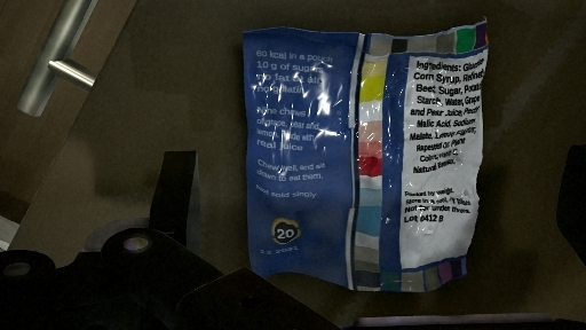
Is the blue sachet at (398, 109) located more distant from the camera compared to the drawer handle at (68, 28)?
Nope.
Can you tell how far the spot at pixel (18, 141) is from the camera in centimetres?
116.1
How far away does the spot at pixel (268, 84) sit from the point where this was shot in centimetres?
17.5
